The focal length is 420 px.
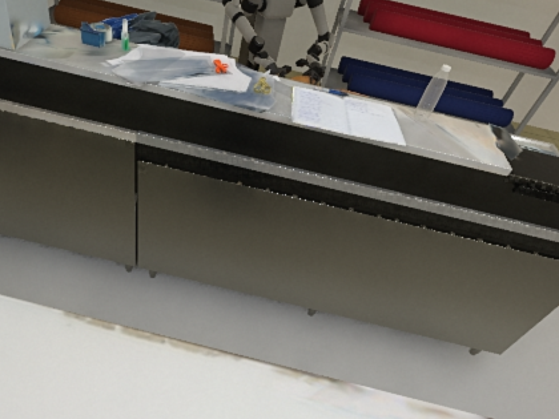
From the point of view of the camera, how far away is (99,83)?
1.562 m

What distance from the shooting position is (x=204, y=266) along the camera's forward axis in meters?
2.157

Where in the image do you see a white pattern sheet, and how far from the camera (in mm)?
(238, 80), 1685 mm

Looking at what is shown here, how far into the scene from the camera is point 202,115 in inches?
63.60

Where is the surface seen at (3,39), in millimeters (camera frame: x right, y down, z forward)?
(-1010, -624, 1470)

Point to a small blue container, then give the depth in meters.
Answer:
[93,31], 1.631 meters

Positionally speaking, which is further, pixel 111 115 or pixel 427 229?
pixel 427 229

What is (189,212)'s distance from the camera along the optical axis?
1.919 metres

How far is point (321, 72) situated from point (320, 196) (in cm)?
71.3

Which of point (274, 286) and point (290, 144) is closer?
point (290, 144)

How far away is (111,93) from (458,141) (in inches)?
53.02

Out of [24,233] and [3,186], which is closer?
[3,186]

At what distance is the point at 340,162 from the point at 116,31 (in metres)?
1.094

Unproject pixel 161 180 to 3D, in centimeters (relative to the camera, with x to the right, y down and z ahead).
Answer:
(-51.6, -12.8, 181.2)

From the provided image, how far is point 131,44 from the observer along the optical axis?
5.702ft

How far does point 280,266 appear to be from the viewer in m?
2.099

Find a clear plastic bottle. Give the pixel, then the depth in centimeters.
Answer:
(431, 88), 168.5 centimeters

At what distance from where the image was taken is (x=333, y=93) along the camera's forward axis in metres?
1.780

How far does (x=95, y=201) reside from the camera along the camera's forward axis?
6.338 ft

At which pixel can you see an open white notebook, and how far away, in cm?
(314, 105), 166.1 cm

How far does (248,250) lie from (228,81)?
31.60 inches
